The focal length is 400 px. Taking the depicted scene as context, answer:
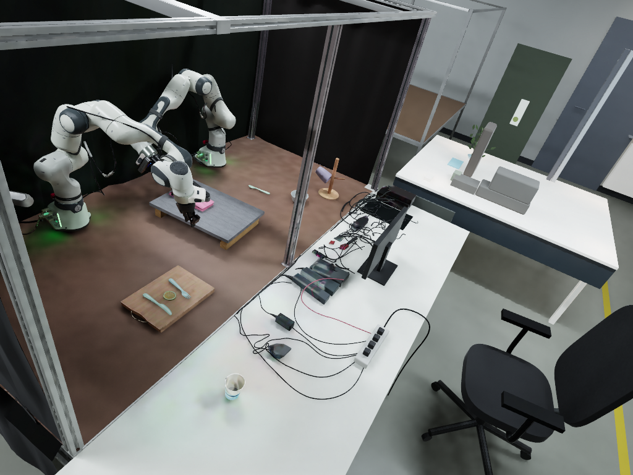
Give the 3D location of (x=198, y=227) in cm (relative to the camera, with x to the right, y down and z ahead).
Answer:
(-62.7, -5.4, 212.4)

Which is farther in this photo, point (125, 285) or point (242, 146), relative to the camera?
point (242, 146)

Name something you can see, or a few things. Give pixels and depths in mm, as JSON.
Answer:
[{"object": "screen", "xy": [378, 253], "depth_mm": 2053}, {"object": "white paper cup", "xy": [230, 380], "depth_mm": 1502}, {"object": "wooden stand", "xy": [333, 194], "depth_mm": 2831}, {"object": "wooden cutting board", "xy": [154, 315], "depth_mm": 1687}]

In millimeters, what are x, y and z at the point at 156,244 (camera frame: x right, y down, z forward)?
(-826, 37, 2073)

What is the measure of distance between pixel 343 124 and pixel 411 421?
2028mm

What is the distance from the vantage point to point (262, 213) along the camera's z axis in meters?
2.334

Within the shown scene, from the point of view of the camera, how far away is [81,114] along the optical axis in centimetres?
157.5

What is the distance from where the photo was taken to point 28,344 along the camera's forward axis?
941 mm

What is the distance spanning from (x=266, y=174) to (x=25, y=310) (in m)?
2.137

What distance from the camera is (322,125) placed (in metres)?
3.028

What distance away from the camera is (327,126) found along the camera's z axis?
9.882 ft

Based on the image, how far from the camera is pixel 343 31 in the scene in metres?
2.658

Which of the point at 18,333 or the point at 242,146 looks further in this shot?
the point at 242,146

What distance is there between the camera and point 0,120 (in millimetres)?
1754

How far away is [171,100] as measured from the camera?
220.5cm

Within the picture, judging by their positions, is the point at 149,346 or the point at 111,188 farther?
the point at 111,188

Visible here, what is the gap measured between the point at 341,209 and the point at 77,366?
1736 mm

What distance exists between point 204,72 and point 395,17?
4.516 ft
